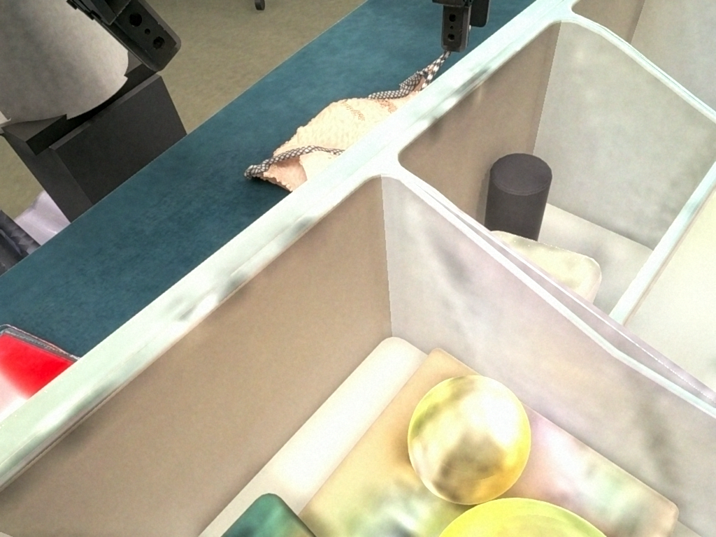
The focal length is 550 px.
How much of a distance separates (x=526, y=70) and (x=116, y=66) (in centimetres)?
54.8

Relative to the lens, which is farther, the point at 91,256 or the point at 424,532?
the point at 91,256

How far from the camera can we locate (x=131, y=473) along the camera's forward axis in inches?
3.42

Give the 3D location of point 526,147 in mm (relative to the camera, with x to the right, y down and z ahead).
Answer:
(47, -34, 153)

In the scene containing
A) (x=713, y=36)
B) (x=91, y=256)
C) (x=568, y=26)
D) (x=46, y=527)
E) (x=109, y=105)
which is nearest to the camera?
(x=46, y=527)

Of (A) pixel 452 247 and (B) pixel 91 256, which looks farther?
(B) pixel 91 256

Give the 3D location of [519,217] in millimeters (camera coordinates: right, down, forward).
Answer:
(40, -13, 136)

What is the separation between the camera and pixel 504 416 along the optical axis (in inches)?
3.82

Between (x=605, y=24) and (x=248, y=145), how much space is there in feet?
1.276

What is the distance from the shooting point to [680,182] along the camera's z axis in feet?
0.434

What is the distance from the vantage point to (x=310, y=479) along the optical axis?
0.400 ft

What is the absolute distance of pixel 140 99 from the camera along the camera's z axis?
587 mm

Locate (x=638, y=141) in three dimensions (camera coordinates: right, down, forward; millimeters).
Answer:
(68, -31, 133)

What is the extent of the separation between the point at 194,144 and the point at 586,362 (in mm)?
477

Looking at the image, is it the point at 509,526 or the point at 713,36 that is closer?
the point at 509,526

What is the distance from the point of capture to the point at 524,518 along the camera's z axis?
8.0 centimetres

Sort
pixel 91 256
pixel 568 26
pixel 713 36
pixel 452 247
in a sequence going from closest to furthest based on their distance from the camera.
pixel 452 247, pixel 568 26, pixel 713 36, pixel 91 256

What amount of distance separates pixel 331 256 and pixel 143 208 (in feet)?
1.335

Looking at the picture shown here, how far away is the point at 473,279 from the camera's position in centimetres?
10.2

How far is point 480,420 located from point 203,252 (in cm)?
35.9

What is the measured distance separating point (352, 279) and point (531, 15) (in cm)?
7.5

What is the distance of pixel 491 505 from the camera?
86mm

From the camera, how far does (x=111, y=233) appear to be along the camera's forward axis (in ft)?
1.472
